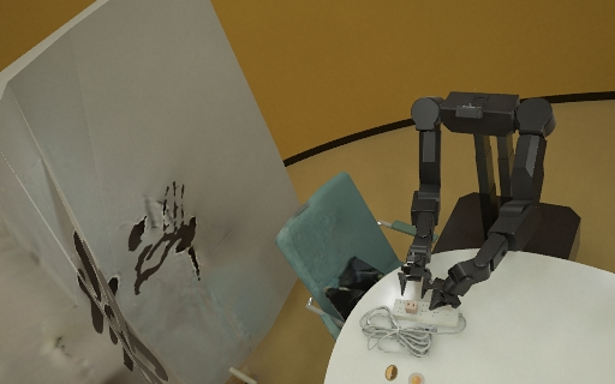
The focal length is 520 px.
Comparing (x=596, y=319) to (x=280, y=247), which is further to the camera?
(x=280, y=247)

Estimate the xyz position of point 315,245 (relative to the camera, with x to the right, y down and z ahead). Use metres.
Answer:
(0.034, 0.230, 2.234)

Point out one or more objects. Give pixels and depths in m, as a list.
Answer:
- grey cable coil (396, 330): 1.766 m

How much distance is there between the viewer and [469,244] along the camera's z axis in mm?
2602

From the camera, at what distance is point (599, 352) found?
61.20 inches

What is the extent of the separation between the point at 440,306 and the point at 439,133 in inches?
27.36

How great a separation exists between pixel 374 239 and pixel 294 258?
46.3 cm

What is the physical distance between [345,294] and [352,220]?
1.267ft

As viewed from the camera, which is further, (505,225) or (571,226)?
(571,226)

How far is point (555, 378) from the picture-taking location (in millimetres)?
1537

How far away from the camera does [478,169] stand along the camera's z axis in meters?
2.262

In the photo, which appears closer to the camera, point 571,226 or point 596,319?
point 596,319

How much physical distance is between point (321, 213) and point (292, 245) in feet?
0.672

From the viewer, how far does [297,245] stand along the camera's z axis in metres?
2.165

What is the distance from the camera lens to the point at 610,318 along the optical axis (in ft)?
5.312

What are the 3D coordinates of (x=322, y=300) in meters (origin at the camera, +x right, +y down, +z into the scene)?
(0.065, 0.472, 2.248)

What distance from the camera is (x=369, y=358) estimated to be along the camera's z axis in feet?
5.803

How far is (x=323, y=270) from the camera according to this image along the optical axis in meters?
2.266
